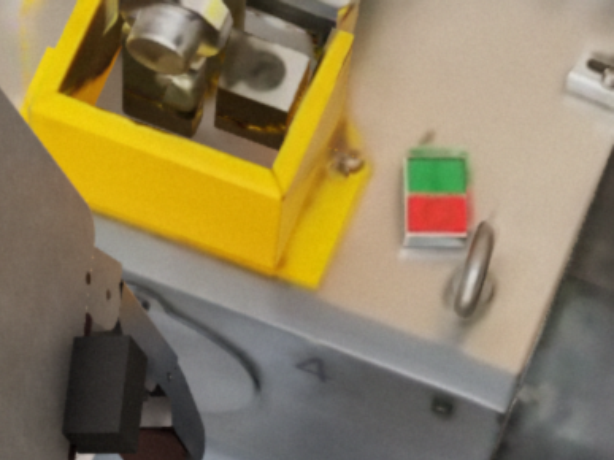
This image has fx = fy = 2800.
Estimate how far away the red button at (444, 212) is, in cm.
129.2
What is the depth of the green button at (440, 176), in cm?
129.2
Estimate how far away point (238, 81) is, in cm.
123.3
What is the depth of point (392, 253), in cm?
126.8
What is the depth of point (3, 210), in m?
1.015
